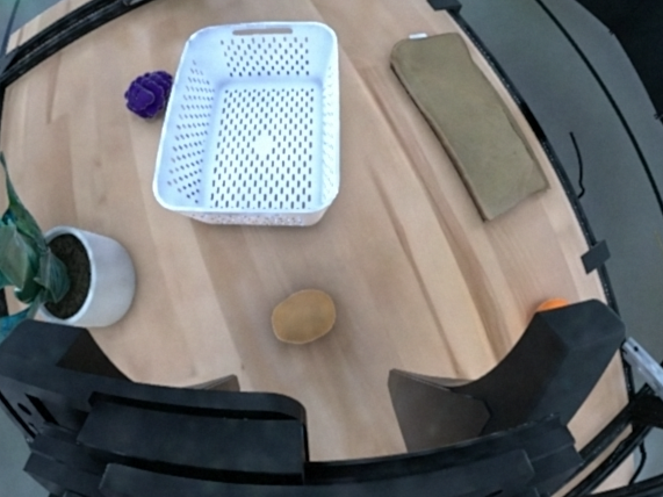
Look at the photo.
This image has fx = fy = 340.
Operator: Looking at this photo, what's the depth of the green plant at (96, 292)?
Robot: Approx. 241 millimeters
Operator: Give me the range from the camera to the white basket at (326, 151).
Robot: Approx. 304 millimeters
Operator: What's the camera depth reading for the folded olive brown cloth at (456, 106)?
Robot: Approx. 348 millimeters
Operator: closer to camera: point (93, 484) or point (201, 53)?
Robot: Point (93, 484)
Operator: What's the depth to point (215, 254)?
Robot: Approx. 318 millimeters
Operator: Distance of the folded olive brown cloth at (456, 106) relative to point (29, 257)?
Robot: Approx. 442 millimeters
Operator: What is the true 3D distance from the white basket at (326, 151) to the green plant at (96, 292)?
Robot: Approx. 247 millimeters
